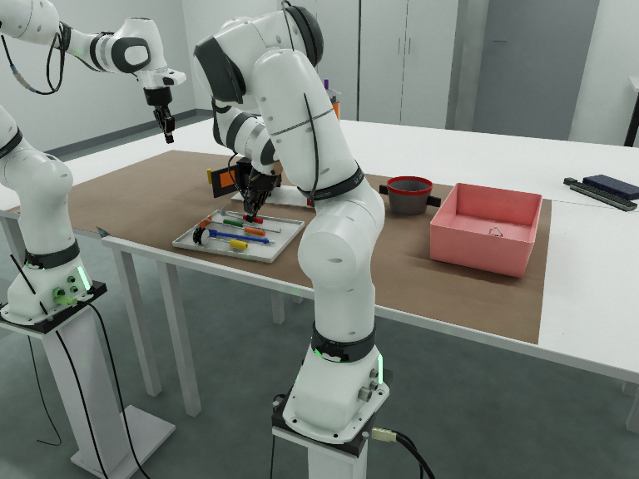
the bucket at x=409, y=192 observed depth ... 1.4 m
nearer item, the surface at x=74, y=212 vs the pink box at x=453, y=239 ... the pink box at x=453, y=239
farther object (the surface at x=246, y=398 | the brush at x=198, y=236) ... the surface at x=246, y=398
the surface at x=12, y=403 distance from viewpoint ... 1.8 m
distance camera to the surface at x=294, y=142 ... 0.7 m
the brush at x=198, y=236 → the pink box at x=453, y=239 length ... 0.7 m
